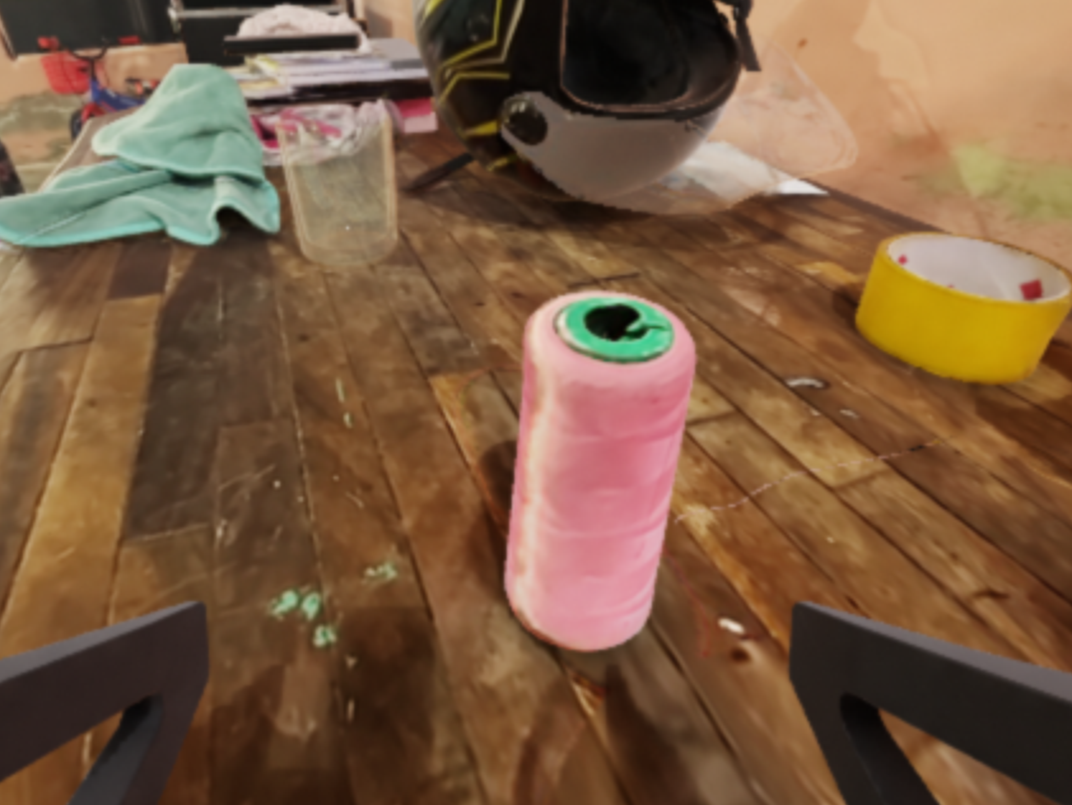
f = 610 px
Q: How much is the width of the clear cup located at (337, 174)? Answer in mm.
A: 74 mm
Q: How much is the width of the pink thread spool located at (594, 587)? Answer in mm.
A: 44 mm
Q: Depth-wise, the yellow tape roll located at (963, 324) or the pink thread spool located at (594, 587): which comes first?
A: The pink thread spool
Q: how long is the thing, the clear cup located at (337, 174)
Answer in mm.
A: 124 mm
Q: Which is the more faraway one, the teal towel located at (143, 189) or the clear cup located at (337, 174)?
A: The teal towel
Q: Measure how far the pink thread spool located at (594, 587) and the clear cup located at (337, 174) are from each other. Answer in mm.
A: 317 mm
